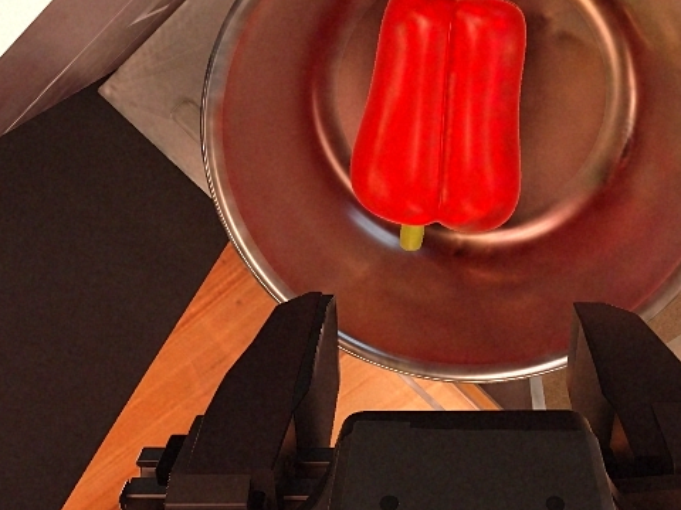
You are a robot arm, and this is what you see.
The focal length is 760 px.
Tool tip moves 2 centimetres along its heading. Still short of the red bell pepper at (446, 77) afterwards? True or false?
True
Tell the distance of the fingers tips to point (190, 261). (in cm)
8.2 centimetres
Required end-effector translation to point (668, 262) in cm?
5.1 centimetres to the right, then 0.2 centimetres up, then 2.9 centimetres forward
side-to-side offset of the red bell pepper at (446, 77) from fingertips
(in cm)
0.2 centimetres to the left
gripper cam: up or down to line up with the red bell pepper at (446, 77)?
Up
